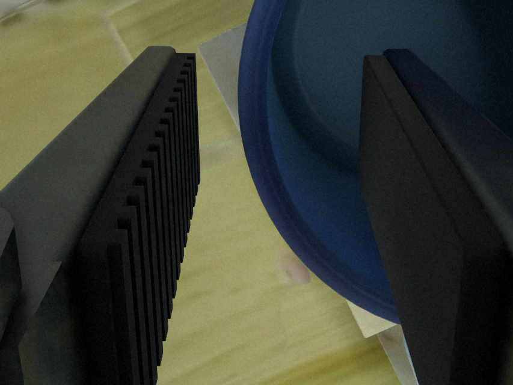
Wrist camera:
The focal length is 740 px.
Q: How far forward until the jaws are level with the surface at column 297, row 48? Use a full sentence.
A: Ignoring sideways offset, the surface at column 297, row 48 is ahead of the fingertips along the gripper's axis by 8.6cm.
Q: Give the horizontal offset in the image from the fingertips to the surface at column 456, row 36. Use a full sentence.
A: The side offset from the fingertips to the surface at column 456, row 36 works out to 4.8cm to the right.
Q: Is the surface at column 341, row 56 to the gripper's left or to its right? Use a full sentence.
A: Compared with the jaws, the surface at column 341, row 56 is off to the right.
Q: how far away is the surface at column 456, row 36 from the camera in this shot
Use a full sentence.
A: The surface at column 456, row 36 has a depth from the camera of 19.6cm.
Q: If I wanted my jaws lined up with the surface at column 297, row 48, how far would I slide sideways? Use a full sentence.
A: Taken left-right from the claw, the surface at column 297, row 48 is located 0.6cm to the right.
